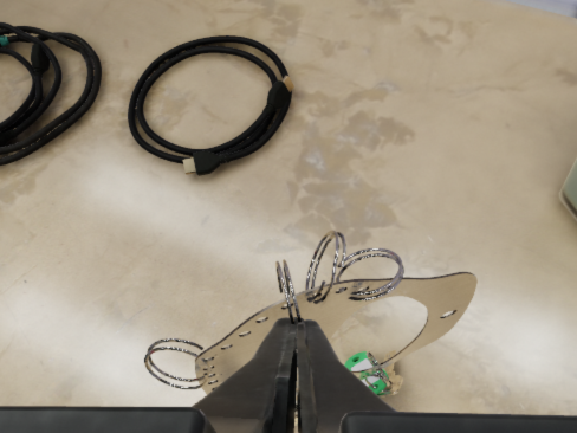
How much distance separates the camera from pixel (x=82, y=211)?
[A] 28.2 cm [B] 45.4 cm

B

If you stretched a string from the metal key holder plate located at (x=330, y=299) straight to the coiled black cable located at (x=37, y=52), how long would it be?
[A] 104.7 cm [B] 49.2 cm [C] 222.5 cm

B

Find the distance between the metal key holder plate located at (x=330, y=299) and the camera.
[A] 9.0 cm [B] 16.1 cm

B

Of the two, pixel (x=66, y=375) and the coiled black cable located at (x=37, y=52), which is closest to the camera?
[A] the coiled black cable located at (x=37, y=52) [B] pixel (x=66, y=375)

B

What's the distance from my viewpoint to pixel (x=413, y=114)?
[A] 45.5 cm [B] 69.7 cm

A

